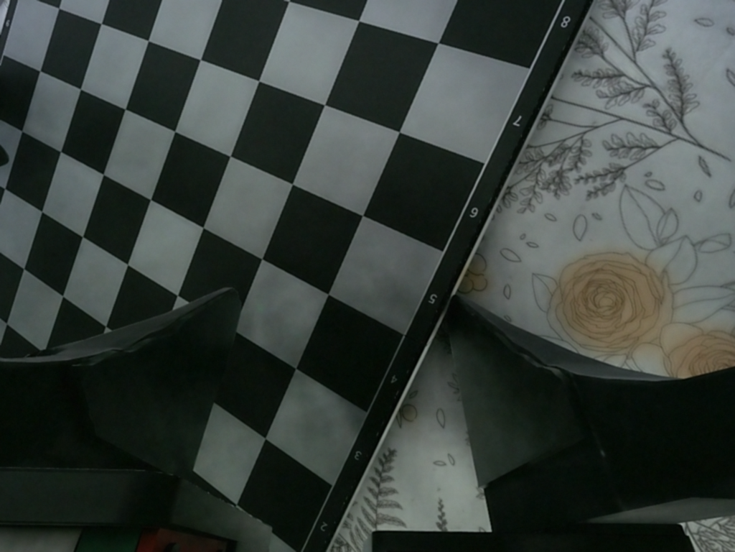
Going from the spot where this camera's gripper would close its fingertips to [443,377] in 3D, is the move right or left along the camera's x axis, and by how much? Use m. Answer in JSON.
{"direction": "right", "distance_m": 0.042}

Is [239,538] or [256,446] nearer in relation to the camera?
[239,538]

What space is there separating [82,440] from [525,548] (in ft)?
0.277

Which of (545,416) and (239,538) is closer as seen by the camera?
(239,538)

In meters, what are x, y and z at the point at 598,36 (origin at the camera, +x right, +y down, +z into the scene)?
(0.090, -0.093, 0.147)

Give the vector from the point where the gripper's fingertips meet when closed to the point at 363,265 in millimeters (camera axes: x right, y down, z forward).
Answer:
(7, -8, 10)

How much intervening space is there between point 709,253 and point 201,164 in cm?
21.2

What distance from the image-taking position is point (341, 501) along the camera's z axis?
15.8 centimetres

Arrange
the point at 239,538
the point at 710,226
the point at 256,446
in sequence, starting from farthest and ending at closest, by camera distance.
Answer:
1. the point at 256,446
2. the point at 710,226
3. the point at 239,538

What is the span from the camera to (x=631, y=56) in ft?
0.471

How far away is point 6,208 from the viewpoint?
0.738 ft

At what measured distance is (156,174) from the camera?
0.189m

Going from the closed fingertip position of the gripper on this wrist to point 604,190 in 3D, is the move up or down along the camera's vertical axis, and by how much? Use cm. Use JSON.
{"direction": "up", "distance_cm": 3.7}

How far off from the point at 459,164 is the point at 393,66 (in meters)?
0.049

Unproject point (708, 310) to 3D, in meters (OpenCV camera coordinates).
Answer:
(0.123, 0.012, 0.136)

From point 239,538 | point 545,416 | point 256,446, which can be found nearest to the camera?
point 239,538

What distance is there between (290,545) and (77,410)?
0.444 feet

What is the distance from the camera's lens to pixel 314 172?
0.162 meters

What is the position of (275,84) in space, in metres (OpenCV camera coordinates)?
(-0.041, -0.085, 0.168)

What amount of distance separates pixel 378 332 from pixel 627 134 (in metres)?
0.122

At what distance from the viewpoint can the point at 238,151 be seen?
0.174 m

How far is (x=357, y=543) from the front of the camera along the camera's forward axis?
0.583ft

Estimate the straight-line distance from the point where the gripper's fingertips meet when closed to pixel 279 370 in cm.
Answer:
5.3

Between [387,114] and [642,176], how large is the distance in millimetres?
100

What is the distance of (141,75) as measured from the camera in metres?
0.193

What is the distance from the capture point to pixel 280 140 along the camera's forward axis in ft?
0.549

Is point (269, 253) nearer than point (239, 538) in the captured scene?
No
